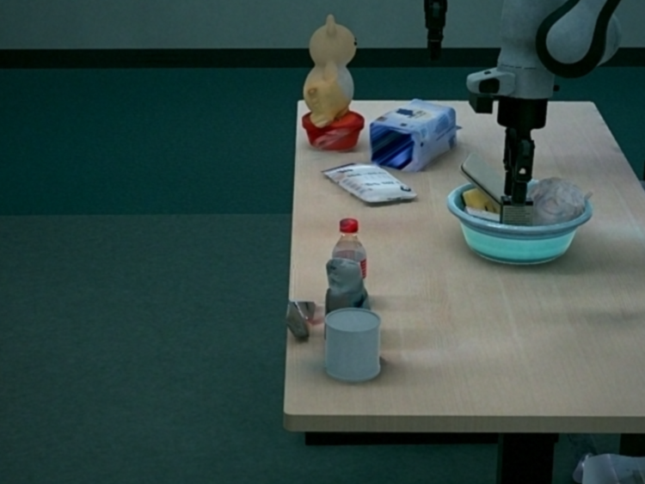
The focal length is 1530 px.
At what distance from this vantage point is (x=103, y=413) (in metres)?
3.509

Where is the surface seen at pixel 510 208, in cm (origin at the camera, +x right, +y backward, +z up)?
(29.3, -238.8, 5.2)

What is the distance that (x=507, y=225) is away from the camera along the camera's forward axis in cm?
235.0

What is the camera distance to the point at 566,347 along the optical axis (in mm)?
2132

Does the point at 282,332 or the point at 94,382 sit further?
the point at 282,332

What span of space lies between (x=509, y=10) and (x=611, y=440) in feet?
4.599

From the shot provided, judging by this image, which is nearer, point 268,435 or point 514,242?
point 514,242

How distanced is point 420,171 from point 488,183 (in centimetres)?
35.3

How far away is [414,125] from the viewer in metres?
2.819

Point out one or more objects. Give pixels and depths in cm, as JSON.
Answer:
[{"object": "red round container", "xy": [332, 140], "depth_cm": 290.9}, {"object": "long case", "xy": [480, 179], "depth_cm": 247.9}, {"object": "white pack", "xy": [372, 190], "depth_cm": 266.0}, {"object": "beige bear toy", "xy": [334, 83], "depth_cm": 287.0}, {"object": "blue tissue pack", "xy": [397, 143], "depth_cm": 280.9}, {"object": "blue basin", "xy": [515, 239], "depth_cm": 236.9}]

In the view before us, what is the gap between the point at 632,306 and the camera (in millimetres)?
2263

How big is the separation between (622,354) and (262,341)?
1.843 metres

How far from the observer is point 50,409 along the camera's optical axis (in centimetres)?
352.3

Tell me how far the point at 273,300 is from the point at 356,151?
1235 mm

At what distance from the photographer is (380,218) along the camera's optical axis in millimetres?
2595

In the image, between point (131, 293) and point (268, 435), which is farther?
point (131, 293)

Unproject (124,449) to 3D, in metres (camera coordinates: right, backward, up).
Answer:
(-0.434, -3.355, -0.454)

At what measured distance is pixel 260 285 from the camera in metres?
4.193
